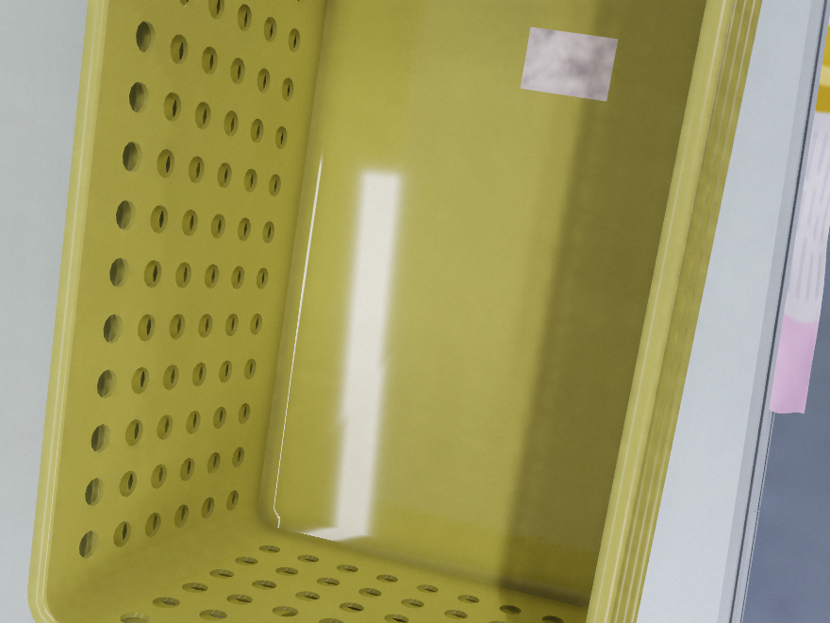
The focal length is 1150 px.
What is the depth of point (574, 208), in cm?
38.9
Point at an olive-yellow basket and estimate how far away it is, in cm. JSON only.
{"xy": [531, 280], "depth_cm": 39.6}
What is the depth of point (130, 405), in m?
0.346
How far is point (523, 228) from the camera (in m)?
0.394
